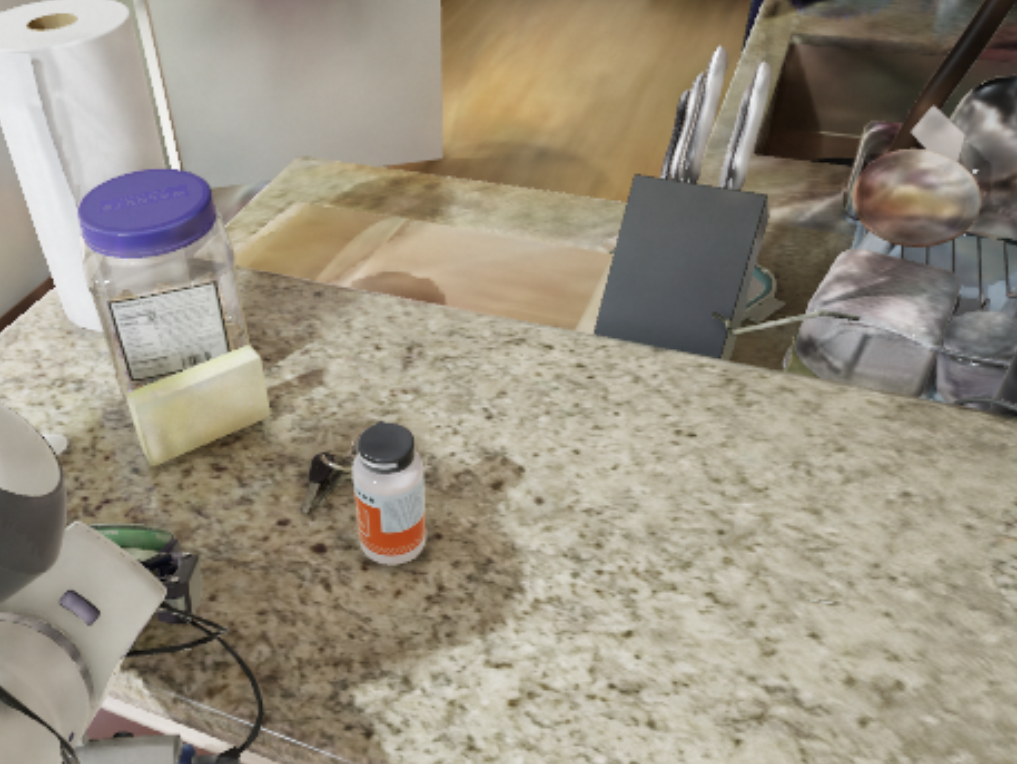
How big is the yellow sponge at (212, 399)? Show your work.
Real size ≈ 11.8 cm
Edge pixels: (136, 430), (264, 380)
Apparent size = √((264 - 136)² + (430 - 380)²) = 137 px
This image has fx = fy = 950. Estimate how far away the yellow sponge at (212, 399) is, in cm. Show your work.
Depth = focal length · real size / apparent size = 950 · 11.8 / 137 = 81.8 cm
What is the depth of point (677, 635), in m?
0.651
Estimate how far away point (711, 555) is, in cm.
70.1
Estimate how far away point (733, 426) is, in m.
0.802
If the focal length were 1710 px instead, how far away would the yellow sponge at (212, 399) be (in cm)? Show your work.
Depth = focal length · real size / apparent size = 1710 · 11.8 / 137 = 147.3 cm
